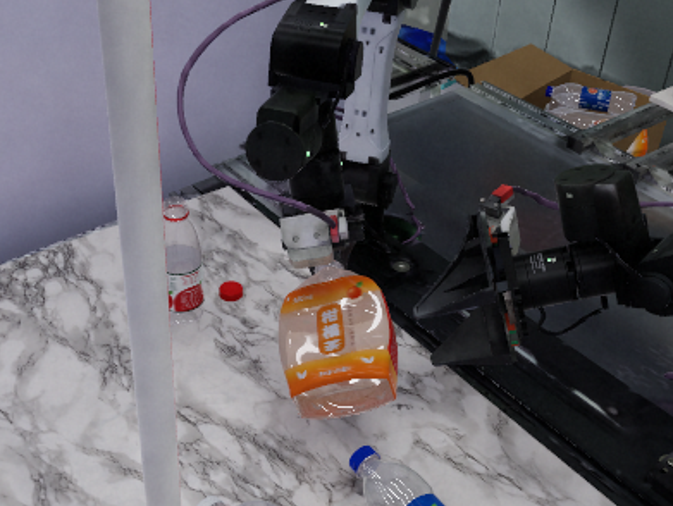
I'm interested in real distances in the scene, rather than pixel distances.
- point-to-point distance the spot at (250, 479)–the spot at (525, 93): 187.6cm.
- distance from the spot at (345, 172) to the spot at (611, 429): 45.2cm.
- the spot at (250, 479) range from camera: 96.6cm.
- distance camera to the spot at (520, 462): 100.6cm.
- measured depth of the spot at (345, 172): 119.3cm.
